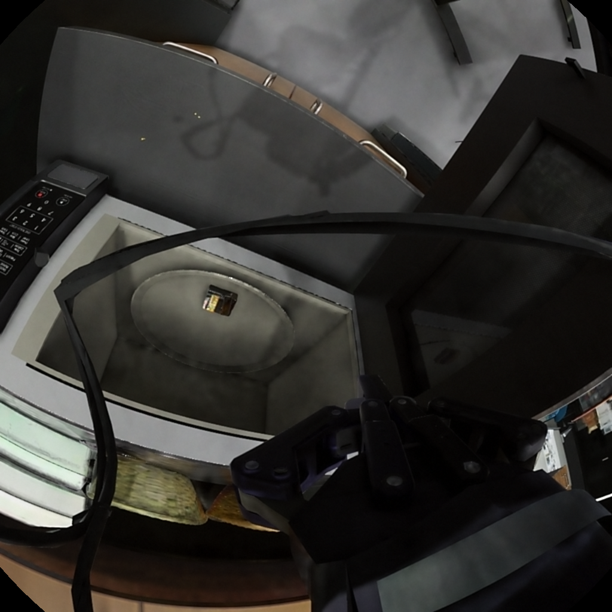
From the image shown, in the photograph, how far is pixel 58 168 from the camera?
0.234 metres

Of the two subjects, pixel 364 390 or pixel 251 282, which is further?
pixel 251 282

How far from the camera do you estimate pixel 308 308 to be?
42.9cm

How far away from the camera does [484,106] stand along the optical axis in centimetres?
80.9

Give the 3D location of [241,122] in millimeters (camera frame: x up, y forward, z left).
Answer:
(215, 271, 75)

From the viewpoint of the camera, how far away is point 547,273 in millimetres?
165

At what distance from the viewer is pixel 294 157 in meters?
0.308

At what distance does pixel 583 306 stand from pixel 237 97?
373 millimetres

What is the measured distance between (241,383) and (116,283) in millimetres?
351

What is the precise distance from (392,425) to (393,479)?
1.22 inches

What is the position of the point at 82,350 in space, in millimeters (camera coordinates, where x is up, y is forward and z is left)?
(-22, 106, 113)

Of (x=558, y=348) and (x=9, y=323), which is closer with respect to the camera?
(x=558, y=348)

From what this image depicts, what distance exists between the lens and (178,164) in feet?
1.000

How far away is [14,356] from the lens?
144mm

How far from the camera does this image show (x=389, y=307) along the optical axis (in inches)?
14.10

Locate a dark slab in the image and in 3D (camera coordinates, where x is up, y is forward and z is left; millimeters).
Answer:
(419, 158), at (393, 622, -303)

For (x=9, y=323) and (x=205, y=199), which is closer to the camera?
(x=9, y=323)

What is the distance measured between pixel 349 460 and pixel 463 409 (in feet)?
0.191
